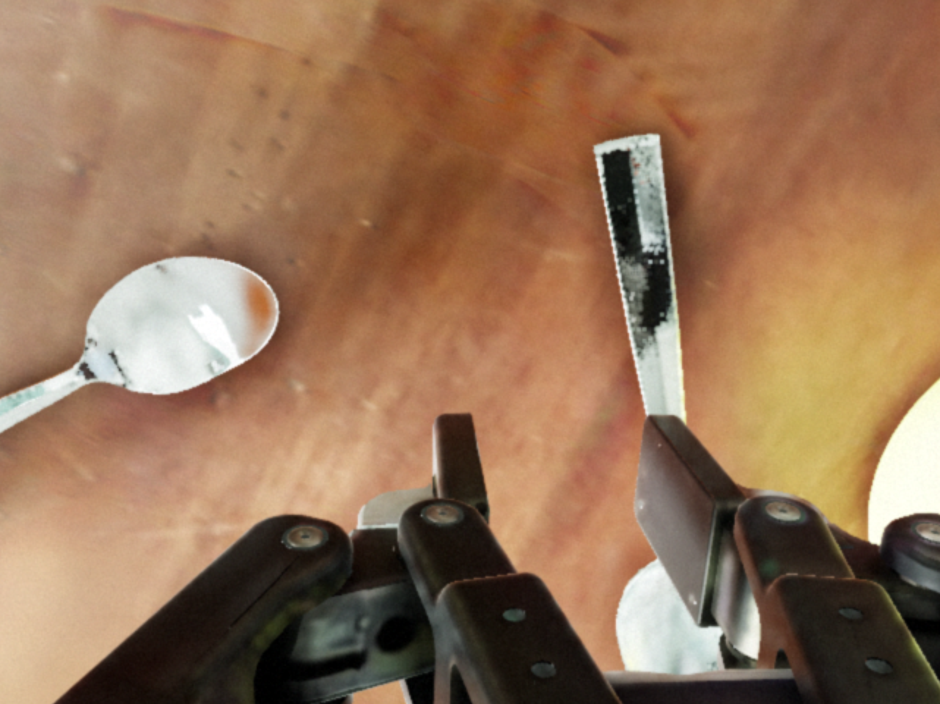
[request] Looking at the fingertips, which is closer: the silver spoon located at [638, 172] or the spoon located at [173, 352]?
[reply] the silver spoon
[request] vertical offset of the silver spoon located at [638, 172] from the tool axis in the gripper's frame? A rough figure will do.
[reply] up 5 centimetres
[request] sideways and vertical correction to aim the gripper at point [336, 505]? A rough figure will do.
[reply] left 5 centimetres, down 4 centimetres
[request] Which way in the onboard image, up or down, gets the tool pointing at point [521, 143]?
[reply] up
